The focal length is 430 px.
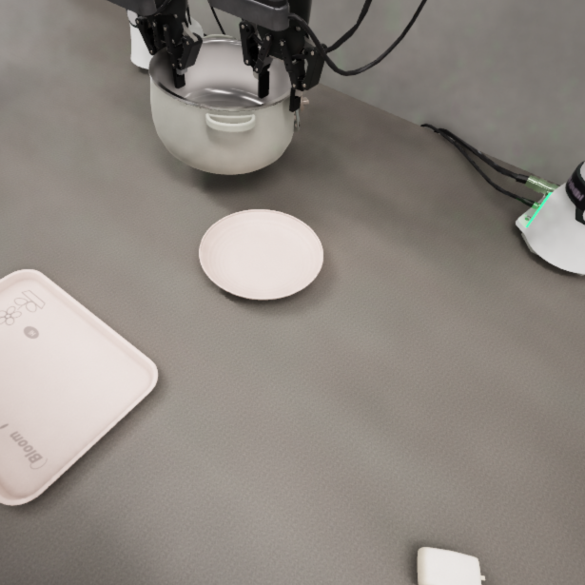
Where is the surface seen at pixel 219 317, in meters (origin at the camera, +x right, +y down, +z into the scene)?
(-0.111, 0.037, 0.652)

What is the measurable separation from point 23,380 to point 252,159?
18.52 inches

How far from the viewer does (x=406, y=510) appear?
0.50 m

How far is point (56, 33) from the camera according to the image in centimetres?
121.1

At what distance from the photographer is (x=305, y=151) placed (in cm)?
94.6

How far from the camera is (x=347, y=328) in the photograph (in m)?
0.66

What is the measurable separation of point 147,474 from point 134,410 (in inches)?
3.32

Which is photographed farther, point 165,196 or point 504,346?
point 165,196

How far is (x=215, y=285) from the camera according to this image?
69.0 centimetres

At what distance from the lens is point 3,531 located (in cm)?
45.7

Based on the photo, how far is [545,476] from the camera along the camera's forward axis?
540 millimetres

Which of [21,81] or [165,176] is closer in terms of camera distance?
[165,176]

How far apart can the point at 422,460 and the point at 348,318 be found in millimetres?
228

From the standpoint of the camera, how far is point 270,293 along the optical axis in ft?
2.22

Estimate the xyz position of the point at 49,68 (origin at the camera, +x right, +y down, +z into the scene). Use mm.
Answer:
(-609, -563, 1087)

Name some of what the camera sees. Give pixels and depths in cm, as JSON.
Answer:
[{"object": "pink plate", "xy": [272, 249], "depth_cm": 74.1}, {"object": "small white block", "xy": [458, 578], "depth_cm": 42.8}]

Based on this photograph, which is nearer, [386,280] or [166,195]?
[386,280]

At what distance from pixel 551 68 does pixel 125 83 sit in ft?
3.11
